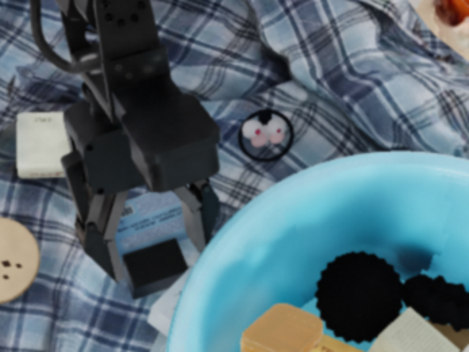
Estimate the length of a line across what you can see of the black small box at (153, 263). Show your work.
Real size ≈ 3.7 cm
Edge pixels: (147, 246), (162, 289)
Apparent size = √((162 − 147)² + (289 − 246)²) = 46 px
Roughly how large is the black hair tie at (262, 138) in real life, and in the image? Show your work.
Real size ≈ 4.9 cm
Edge pixels: (246, 155), (285, 116)
Apparent size = √((285 − 246)² + (155 − 116)²) = 55 px
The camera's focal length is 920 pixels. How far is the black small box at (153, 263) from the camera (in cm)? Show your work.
Depth = focal length × real size / apparent size = 920 × 3.7 / 46 = 74.0 cm
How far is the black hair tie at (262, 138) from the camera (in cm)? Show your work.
Depth = focal length × real size / apparent size = 920 × 4.9 / 55 = 82.0 cm
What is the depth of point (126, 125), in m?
0.517
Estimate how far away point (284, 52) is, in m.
0.737
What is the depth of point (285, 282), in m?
0.683
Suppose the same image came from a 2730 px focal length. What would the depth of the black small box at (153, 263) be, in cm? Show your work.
Depth = focal length × real size / apparent size = 2730 × 3.7 / 46 = 219.6 cm
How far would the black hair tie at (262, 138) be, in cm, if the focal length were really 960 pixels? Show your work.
Depth = focal length × real size / apparent size = 960 × 4.9 / 55 = 85.5 cm
